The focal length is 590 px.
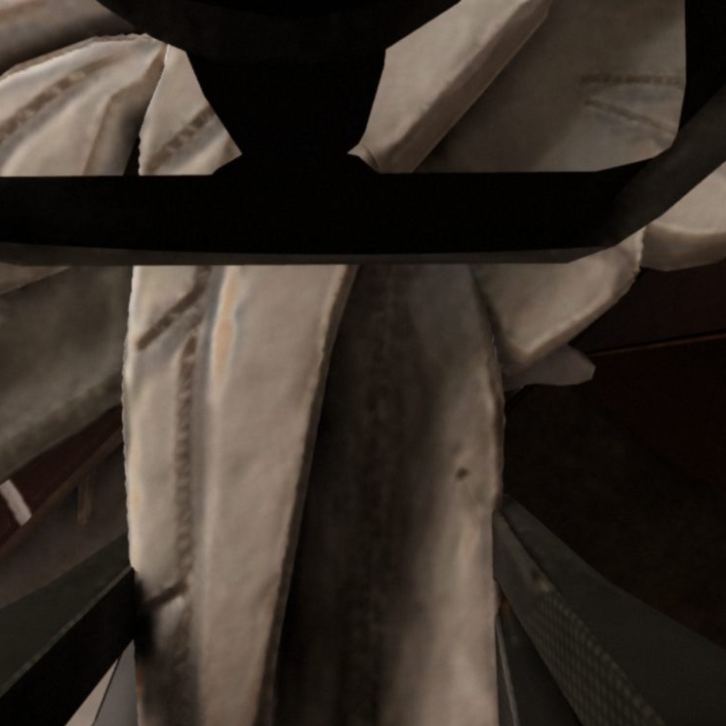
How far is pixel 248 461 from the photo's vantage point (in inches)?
3.07

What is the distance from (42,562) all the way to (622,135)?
186 mm

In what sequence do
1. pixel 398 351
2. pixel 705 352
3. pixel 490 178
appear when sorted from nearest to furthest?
pixel 490 178, pixel 398 351, pixel 705 352

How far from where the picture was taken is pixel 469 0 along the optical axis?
8.7cm

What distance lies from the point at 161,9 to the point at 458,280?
0.089 m

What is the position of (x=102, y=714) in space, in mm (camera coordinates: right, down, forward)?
(-38, 51, 85)

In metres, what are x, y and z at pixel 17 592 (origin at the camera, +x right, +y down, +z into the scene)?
(-0.102, 0.068, 0.173)

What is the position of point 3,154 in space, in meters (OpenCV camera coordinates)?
(-0.051, -0.030, 0.083)

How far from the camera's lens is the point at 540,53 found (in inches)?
4.20

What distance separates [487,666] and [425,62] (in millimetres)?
93

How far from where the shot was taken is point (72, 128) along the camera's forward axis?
8.3cm

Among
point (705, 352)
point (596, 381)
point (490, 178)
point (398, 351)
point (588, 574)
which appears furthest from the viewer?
point (596, 381)

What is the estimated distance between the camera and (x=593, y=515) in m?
0.714

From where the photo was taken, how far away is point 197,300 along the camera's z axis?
0.261 feet

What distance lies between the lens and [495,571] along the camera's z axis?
94mm

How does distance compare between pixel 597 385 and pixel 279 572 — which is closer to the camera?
pixel 279 572

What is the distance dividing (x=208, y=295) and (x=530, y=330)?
0.054 meters

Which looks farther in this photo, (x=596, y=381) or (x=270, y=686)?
(x=596, y=381)

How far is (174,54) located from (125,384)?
4.7cm

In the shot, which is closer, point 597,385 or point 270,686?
point 270,686

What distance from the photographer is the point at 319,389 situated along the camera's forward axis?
0.267 ft

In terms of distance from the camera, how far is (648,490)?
28.19 inches
